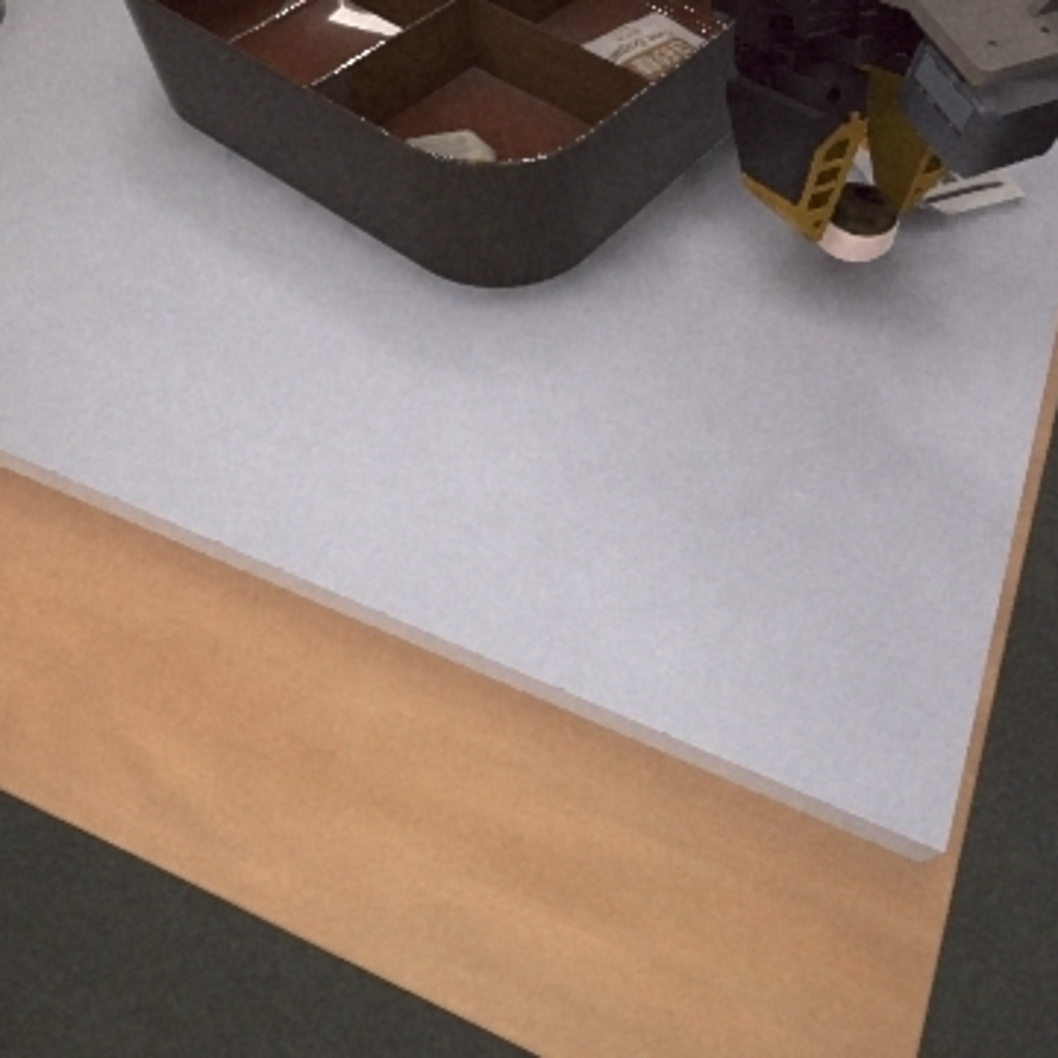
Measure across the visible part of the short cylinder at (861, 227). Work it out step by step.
Real span ≈ 3.6 cm
Opposite edges: (846, 261), (879, 188)
Span in the image = √((879 - 846)² + (261 - 188)²) = 80 px
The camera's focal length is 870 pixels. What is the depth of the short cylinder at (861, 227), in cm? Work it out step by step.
Distance = focal length · real span / span in the image = 870 · 3.6 / 80 = 39.1 cm
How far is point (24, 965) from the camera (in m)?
0.752
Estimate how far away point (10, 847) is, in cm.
80.0
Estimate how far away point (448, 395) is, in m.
0.347
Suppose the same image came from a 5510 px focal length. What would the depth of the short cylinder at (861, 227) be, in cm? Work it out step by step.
Distance = focal length · real span / span in the image = 5510 · 3.6 / 80 = 247.9 cm
